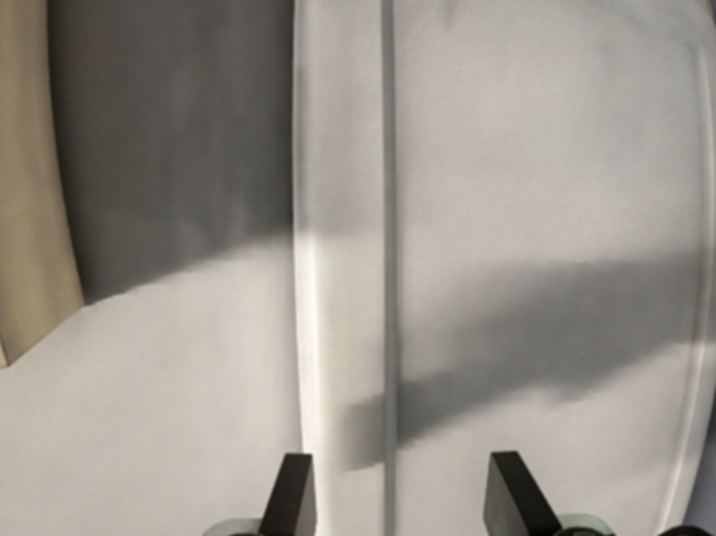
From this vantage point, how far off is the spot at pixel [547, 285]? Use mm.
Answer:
Approximately 151mm.
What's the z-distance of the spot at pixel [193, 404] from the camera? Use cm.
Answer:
Approximately 13.2cm.
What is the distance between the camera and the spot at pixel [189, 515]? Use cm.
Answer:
Approximately 13.4cm.
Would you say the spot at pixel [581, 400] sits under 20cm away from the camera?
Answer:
Yes.
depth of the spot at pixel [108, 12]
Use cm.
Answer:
Approximately 11.4cm.
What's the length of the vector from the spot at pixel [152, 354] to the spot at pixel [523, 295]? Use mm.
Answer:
Approximately 115mm.
